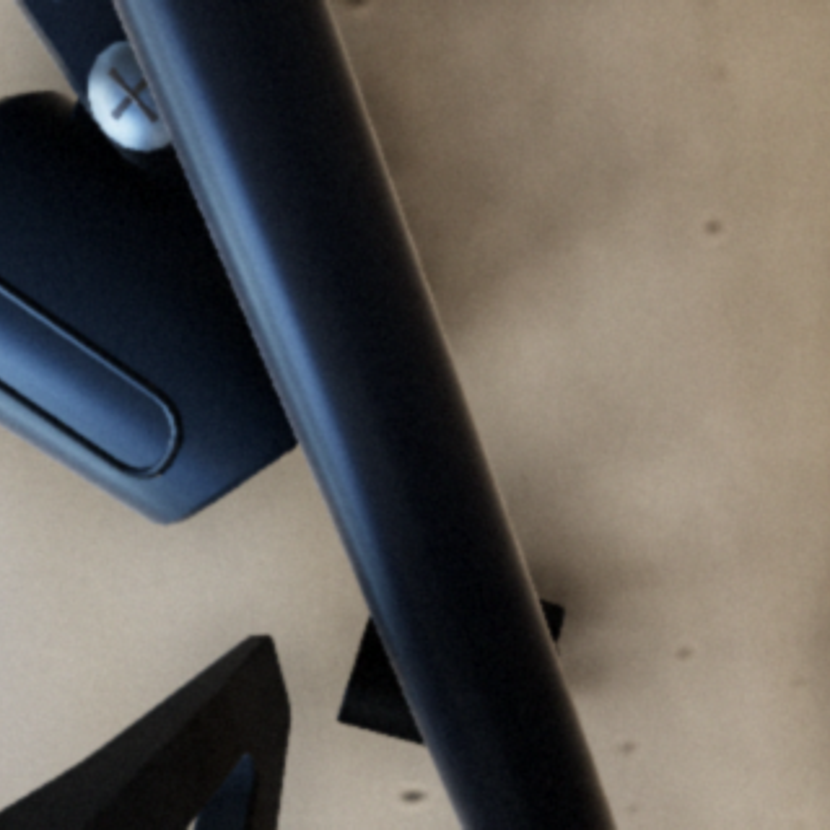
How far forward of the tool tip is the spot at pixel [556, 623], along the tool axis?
Something like 5 mm.
